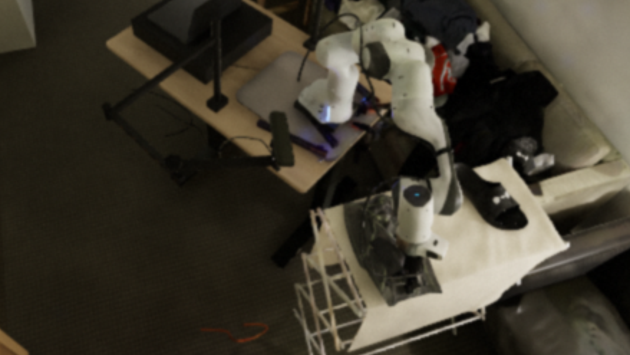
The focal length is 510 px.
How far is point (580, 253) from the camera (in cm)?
202.7
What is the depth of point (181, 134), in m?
3.101
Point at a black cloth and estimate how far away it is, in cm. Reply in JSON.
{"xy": [475, 120], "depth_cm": 245.3}
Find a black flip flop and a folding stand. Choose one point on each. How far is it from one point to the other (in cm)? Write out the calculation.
Black flip flop: pixel (513, 216), depth ≈ 166.8 cm
Folding stand: pixel (350, 303), depth ≈ 153.4 cm
Offset in the image plane ≈ 60.5 cm
Depth offset = 166.8 - 153.4 = 13.4 cm
Distance = √(offset in the image plane² + depth offset²) = √(60.5² + 13.4²) = 62.0 cm
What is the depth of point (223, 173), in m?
2.955
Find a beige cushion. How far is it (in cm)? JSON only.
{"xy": [590, 147], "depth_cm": 221.1}
